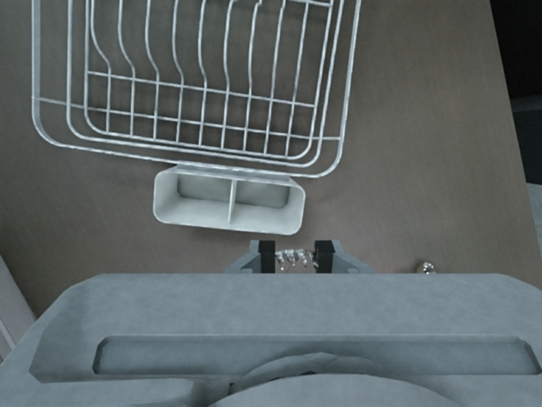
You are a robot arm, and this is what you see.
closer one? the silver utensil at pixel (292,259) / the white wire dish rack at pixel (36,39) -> silver utensil
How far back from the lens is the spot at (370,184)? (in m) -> 0.436
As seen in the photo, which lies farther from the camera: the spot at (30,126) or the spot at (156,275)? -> spot at (30,126)
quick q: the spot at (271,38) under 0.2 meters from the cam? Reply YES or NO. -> NO
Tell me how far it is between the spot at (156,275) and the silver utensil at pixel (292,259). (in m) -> 0.069
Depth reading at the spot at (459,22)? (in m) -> 0.403
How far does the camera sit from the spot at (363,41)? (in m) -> 0.400
